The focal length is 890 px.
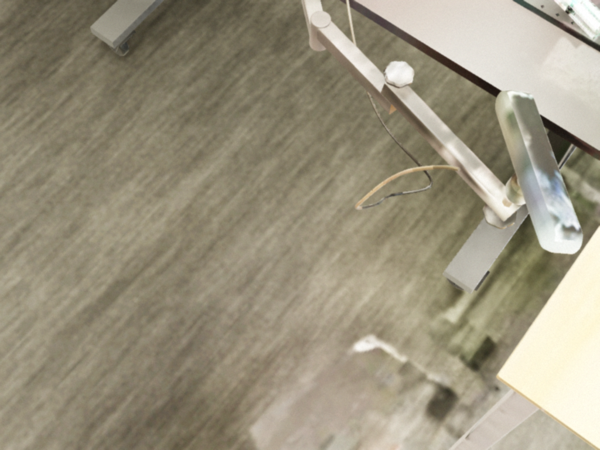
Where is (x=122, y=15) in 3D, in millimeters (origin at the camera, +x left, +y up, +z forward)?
(423, 498, 2124)

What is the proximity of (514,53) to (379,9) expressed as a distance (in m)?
0.210

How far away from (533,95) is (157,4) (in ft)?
3.820

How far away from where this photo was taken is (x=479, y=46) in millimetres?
1318

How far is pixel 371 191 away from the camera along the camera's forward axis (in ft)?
3.503

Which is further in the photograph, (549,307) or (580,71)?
(580,71)

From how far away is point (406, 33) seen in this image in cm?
132.7

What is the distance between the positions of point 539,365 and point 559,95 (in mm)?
402

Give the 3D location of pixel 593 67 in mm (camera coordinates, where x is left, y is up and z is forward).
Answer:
(-429, 230, 1308)

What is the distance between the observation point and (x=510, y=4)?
1.350 metres

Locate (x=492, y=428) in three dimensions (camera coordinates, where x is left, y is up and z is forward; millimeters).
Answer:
(-306, -323, 1421)

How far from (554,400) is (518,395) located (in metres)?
0.126

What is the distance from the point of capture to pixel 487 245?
1.908 metres

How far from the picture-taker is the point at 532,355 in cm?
113.5

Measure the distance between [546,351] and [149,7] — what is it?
4.551 ft

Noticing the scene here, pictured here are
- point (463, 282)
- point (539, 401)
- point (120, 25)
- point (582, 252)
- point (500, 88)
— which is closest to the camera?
point (539, 401)

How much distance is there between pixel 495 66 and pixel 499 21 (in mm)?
80

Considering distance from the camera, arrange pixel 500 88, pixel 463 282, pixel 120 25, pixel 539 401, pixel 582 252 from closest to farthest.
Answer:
pixel 539 401, pixel 582 252, pixel 500 88, pixel 463 282, pixel 120 25

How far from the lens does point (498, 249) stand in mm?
1906

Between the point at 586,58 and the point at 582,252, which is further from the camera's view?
the point at 586,58

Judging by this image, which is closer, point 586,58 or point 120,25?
point 586,58

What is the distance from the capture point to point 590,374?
1127 millimetres

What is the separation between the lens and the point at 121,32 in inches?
82.88
